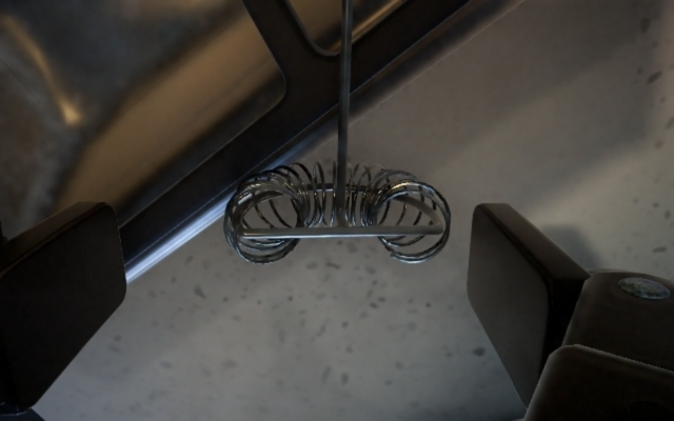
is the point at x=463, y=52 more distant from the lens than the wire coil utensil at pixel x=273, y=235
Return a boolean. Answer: true
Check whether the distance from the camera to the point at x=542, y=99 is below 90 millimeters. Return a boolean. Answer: false
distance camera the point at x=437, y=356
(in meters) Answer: 0.183
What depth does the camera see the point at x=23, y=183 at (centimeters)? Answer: 16.9
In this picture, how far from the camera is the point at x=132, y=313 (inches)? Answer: 7.1
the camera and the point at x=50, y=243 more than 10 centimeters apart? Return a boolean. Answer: false
